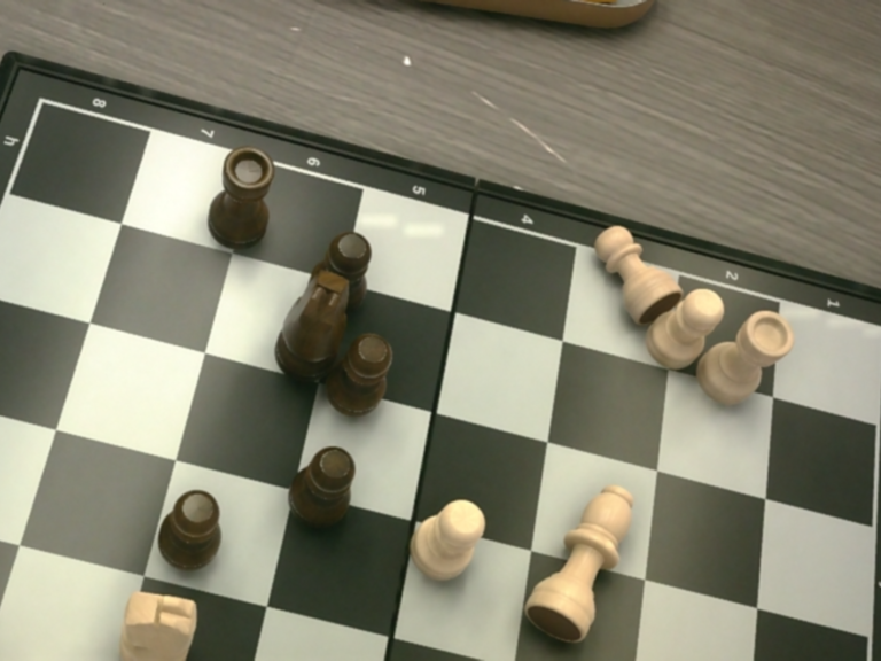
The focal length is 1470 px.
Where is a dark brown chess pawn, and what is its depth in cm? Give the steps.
Pixel: (319, 480)
Opposite edges: (297, 473), (350, 500)
Size in pixels = sqrt((350 - 297)**2 + (500 - 473)**2) = 59 px
Actual size ~ 1.5 cm
Distance = focal length * actual size / size in pixels = 1470 * 1.5 / 59 = 37.4 cm
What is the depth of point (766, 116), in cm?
48.3
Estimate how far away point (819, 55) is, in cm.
49.8
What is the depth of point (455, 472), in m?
0.391
